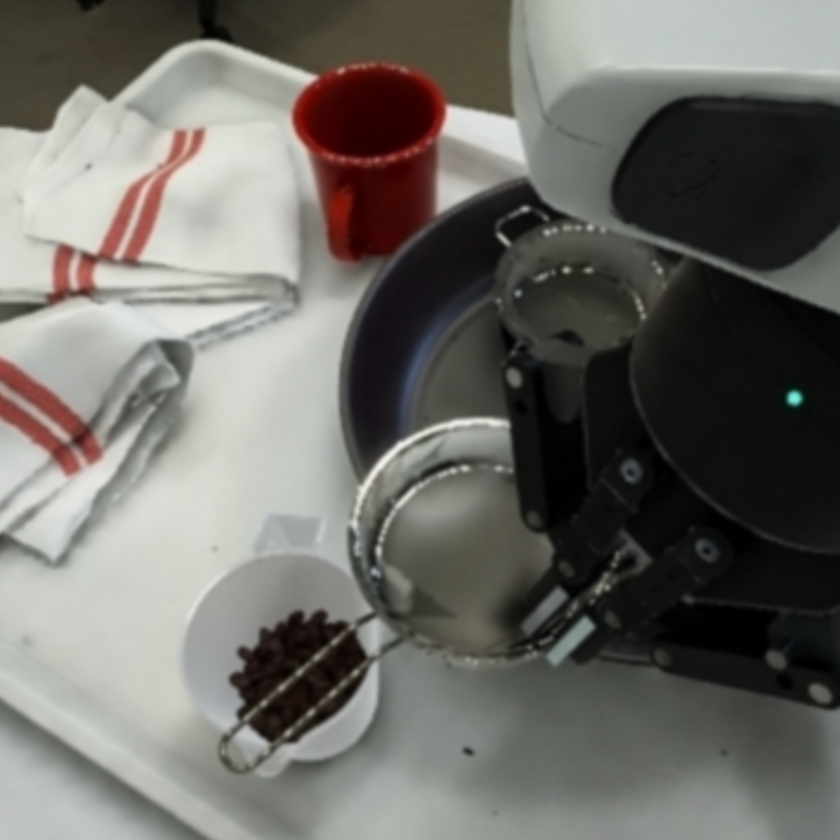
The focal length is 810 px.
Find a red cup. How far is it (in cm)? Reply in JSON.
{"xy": [362, 128], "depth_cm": 53.3}
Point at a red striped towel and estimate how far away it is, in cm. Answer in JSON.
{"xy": [100, 180], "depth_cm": 53.7}
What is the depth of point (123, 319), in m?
0.435
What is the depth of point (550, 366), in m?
0.224
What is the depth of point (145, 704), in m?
0.399
